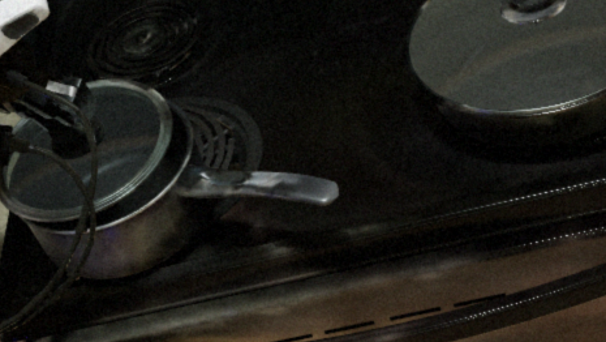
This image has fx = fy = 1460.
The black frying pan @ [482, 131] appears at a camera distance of 1.4 m.
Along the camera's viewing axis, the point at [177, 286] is 1.4 m out.
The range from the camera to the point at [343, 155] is 1.5 m.
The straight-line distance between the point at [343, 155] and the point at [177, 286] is 0.2 m.
